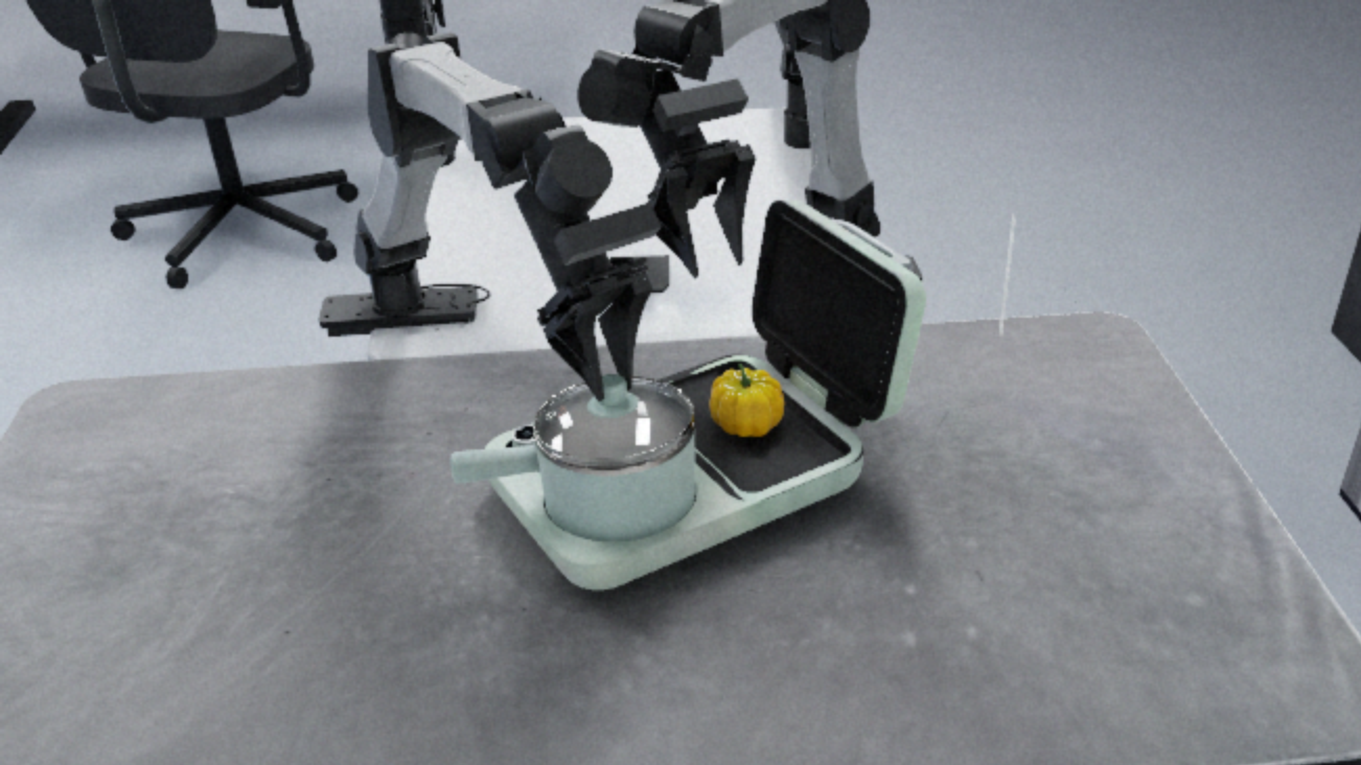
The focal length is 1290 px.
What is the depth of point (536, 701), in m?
1.171
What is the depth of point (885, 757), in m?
1.123
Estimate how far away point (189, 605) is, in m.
1.266
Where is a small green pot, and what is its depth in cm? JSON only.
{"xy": [663, 477], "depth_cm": 124.5}
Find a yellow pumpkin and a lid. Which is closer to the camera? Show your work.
Yellow pumpkin: pixel (743, 410), depth ≈ 139.0 cm
Lid: pixel (586, 442), depth ≈ 122.2 cm
Depths: 122.2 < 139.0
Answer: lid
